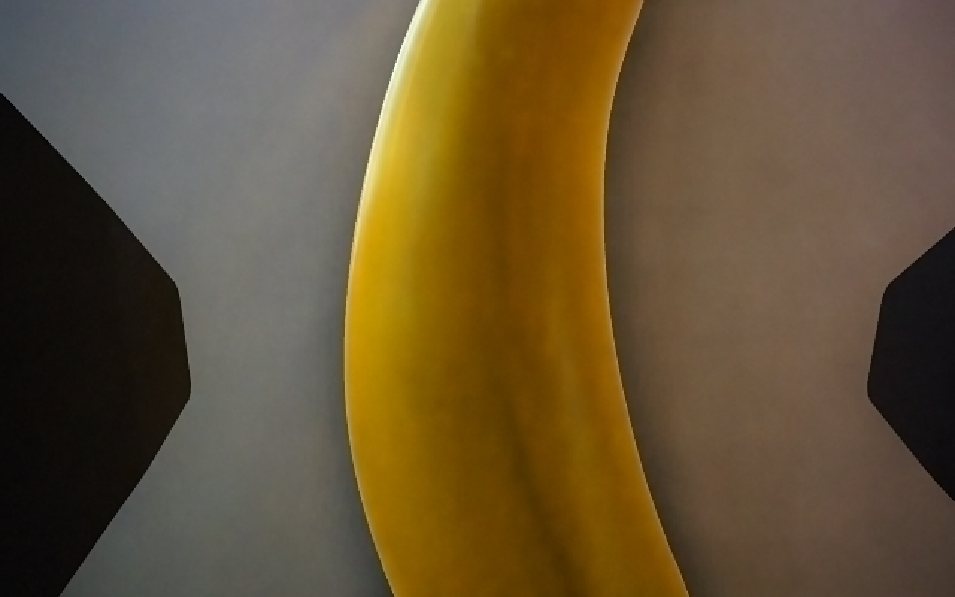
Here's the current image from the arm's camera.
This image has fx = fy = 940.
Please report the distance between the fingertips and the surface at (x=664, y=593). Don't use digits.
Forty-one millimetres.
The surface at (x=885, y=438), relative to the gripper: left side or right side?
Right.
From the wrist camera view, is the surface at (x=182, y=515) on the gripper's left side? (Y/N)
Y.
